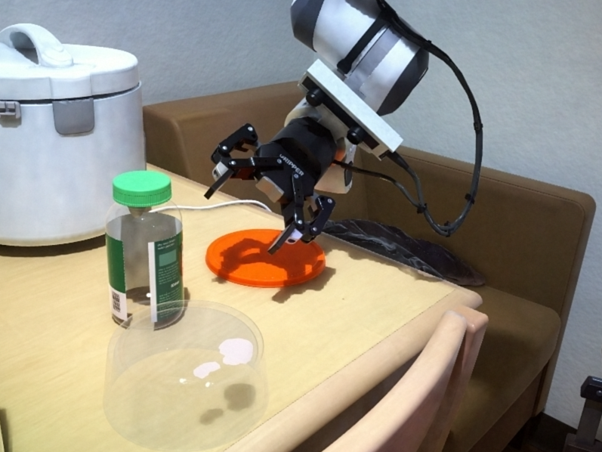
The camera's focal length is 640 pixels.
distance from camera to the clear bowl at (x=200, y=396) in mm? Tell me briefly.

About 508 mm from the camera.

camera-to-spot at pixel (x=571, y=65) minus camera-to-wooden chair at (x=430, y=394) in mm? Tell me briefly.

About 927 mm further away.

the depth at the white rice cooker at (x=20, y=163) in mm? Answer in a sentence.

It's roughly 756 mm from the lens.

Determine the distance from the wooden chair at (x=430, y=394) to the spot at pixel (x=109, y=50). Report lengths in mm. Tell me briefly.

Estimated: 691 mm.

